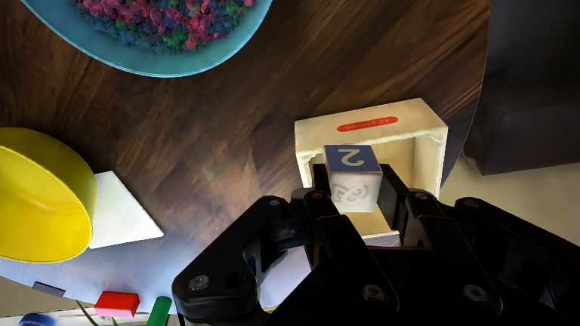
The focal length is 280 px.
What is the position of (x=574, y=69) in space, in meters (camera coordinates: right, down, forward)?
(0.895, -0.296, 0.896)

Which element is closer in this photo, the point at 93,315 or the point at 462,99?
the point at 462,99

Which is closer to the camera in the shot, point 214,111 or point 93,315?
point 214,111

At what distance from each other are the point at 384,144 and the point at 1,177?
45.2cm

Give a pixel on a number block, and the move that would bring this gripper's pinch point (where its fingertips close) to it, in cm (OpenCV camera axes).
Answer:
[349, 178], offset (-0.3, -0.1, -1.8)

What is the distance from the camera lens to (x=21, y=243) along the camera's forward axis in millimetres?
339

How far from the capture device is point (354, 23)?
247mm

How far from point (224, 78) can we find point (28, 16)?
16.9 centimetres

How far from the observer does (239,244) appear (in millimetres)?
94

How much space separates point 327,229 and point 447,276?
3.6 cm

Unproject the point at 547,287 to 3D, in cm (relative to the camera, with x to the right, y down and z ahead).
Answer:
(8.0, 3.9, 8.9)

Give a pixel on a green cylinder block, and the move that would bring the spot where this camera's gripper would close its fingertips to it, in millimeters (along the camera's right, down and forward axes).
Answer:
(157, 309), offset (-262, 242, 316)

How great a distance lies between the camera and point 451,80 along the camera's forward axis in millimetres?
276

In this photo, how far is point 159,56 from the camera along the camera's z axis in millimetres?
215

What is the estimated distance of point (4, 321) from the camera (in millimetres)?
953

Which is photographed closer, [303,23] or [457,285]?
[457,285]

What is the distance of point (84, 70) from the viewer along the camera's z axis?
0.270 meters

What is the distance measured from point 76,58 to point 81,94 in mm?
37

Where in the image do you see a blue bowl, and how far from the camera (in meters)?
[99,48], 0.201 meters

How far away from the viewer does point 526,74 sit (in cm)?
90.4
